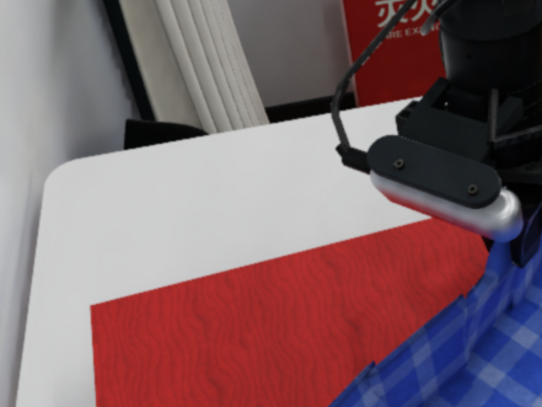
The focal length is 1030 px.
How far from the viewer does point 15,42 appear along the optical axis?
3.654 ft

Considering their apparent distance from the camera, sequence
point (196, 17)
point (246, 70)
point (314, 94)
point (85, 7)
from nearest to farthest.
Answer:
point (85, 7), point (196, 17), point (246, 70), point (314, 94)

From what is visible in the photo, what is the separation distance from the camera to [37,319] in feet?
3.02

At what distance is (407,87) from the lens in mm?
1813

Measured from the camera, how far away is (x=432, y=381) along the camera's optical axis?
667 mm

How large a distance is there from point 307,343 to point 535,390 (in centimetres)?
16.7

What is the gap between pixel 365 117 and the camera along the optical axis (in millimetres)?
1041

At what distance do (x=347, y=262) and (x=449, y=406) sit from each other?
163 mm

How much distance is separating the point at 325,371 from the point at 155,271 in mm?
262

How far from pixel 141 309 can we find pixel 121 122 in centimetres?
81.4

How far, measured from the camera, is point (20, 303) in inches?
38.26

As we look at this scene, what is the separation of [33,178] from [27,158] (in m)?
0.02

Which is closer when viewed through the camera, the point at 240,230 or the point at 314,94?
the point at 240,230

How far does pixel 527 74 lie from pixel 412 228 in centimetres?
29.0

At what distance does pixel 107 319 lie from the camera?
2.628ft

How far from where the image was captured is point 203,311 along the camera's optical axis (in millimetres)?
788

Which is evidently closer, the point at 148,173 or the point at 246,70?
the point at 148,173

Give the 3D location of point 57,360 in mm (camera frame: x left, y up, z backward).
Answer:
(180, -133, -882)

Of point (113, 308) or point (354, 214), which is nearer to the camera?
point (113, 308)

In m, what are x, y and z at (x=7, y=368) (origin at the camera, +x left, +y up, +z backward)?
(0.227, -0.143, -0.908)

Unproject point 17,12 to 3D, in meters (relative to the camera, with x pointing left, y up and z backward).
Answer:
(0.273, 0.206, -1.144)

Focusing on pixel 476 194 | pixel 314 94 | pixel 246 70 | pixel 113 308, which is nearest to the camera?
pixel 476 194

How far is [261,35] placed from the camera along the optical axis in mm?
2090
